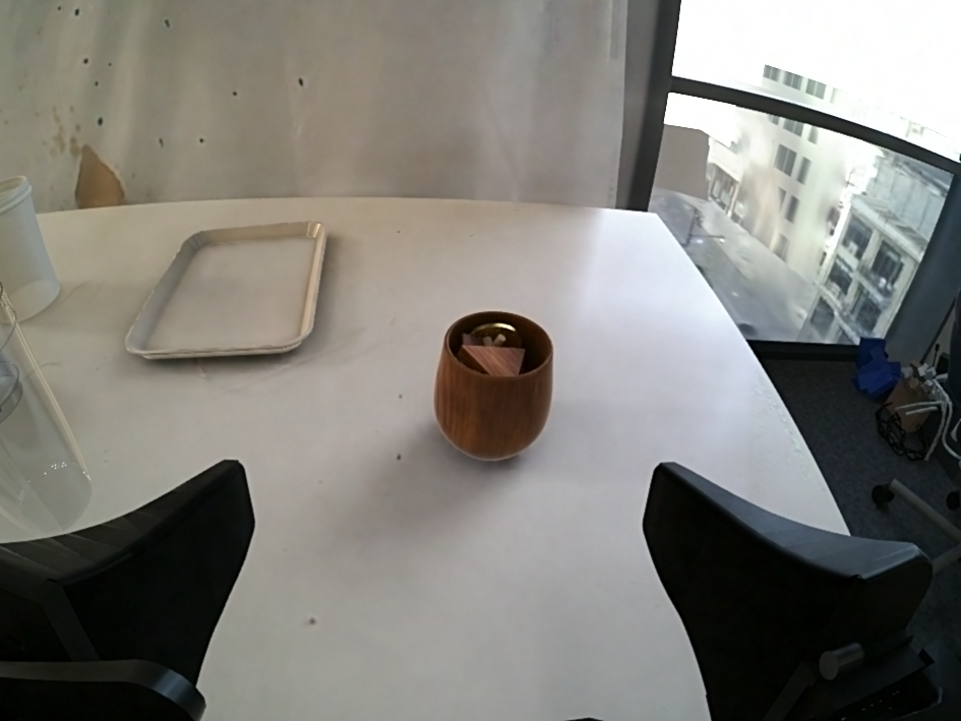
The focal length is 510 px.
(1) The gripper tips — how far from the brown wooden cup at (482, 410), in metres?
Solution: Around 0.169 metres
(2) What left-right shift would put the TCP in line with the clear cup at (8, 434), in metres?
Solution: Left: 0.234 metres
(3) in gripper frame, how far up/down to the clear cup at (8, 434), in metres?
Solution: Down: 0.035 metres
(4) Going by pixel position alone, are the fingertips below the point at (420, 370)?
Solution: Yes
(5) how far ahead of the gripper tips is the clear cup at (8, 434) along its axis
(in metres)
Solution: Around 0.076 metres
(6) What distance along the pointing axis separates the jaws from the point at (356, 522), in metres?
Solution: Around 0.145 metres
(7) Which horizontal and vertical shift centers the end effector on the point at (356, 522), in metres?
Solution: Left: 0.053 metres, down: 0.114 metres
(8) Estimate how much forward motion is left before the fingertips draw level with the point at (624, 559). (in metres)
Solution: Around 0.120 metres
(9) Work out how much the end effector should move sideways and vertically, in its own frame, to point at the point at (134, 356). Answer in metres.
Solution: Left: 0.278 metres, down: 0.056 metres
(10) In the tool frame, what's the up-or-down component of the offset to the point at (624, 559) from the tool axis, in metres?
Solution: Down: 0.128 metres
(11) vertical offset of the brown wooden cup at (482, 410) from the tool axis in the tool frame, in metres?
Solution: Down: 0.047 metres
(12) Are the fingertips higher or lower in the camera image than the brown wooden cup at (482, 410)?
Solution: Lower
